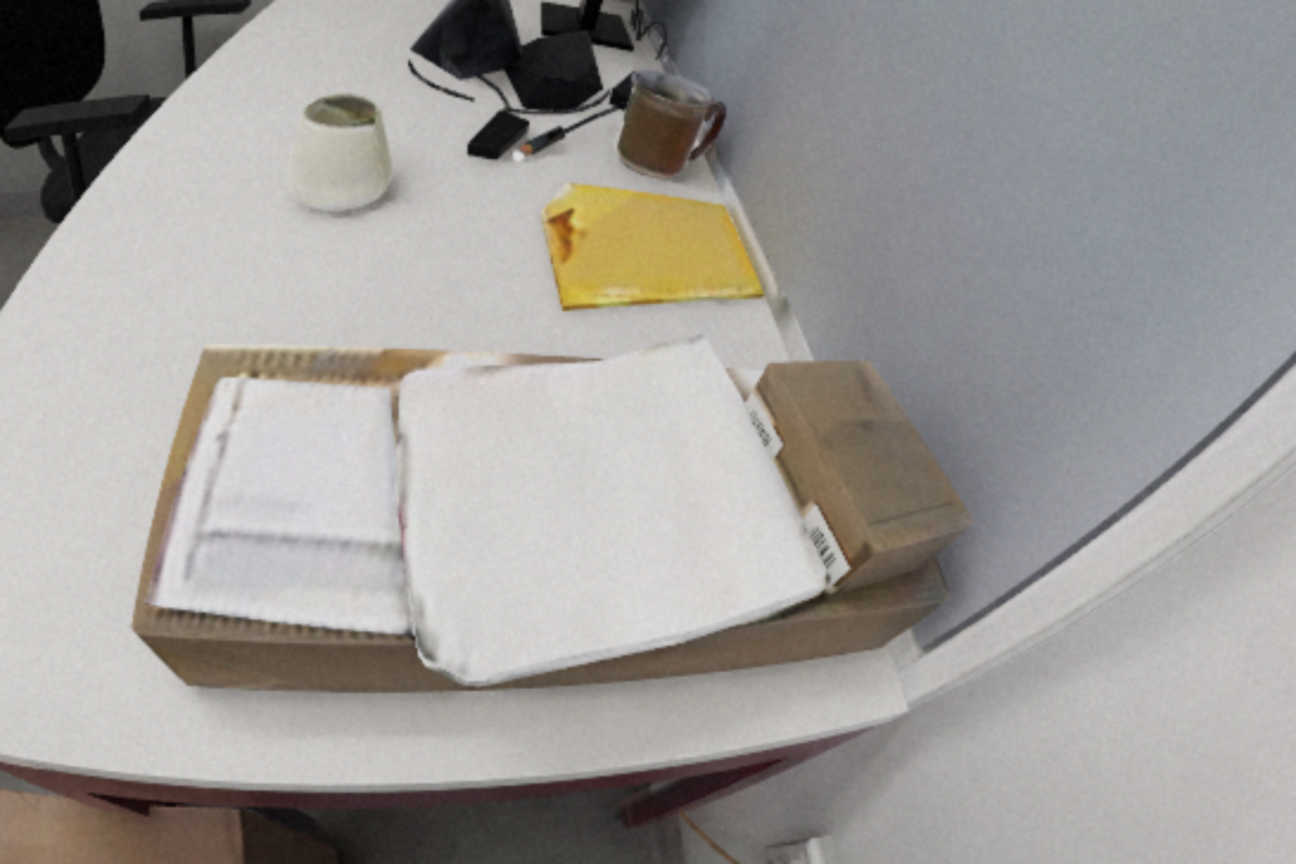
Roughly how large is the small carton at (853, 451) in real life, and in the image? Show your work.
Physical size: about 13.4 cm
Opposite edges: (815, 361), (904, 572)
Size in the image = sqrt((904 - 815)^2 + (572 - 361)^2) = 229 px
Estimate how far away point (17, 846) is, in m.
0.34
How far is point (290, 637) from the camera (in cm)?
25.5
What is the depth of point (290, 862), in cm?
57.2
